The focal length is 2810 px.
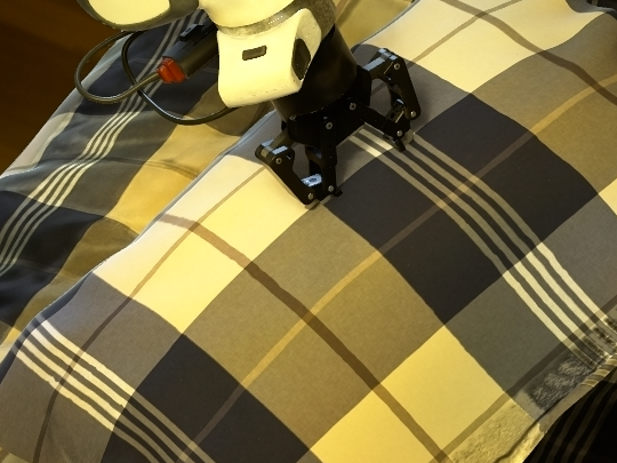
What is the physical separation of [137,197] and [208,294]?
0.503m

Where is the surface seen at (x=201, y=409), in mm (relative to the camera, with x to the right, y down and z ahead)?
(-85, 141, 2224)

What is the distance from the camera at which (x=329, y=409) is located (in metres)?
2.196

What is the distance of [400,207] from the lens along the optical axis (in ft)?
7.363

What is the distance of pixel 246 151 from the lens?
2.359 metres

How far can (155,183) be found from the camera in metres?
2.748

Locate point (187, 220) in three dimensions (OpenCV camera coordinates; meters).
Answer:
(-0.100, -0.009, 2.323)

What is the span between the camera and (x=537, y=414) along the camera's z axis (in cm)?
219.7

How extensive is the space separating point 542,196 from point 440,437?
0.210 meters

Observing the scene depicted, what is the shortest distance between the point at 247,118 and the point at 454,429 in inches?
26.35

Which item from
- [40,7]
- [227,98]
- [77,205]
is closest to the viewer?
[227,98]

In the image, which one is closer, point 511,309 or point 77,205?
point 511,309

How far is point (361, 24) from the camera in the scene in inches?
112.27

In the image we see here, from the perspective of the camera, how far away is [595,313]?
2230 millimetres

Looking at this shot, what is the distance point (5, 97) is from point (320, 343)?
1.610m

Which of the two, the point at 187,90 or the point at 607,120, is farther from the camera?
the point at 187,90

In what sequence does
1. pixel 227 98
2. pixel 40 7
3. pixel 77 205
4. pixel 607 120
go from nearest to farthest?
pixel 227 98 < pixel 607 120 < pixel 77 205 < pixel 40 7

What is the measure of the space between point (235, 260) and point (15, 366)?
0.227m

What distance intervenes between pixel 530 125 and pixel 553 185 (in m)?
0.059

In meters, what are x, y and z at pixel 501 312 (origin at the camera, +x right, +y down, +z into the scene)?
(0.152, 0.064, 2.224)

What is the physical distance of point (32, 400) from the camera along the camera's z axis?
7.636ft

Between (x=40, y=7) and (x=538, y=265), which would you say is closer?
(x=538, y=265)

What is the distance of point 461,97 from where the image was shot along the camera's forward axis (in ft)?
7.583
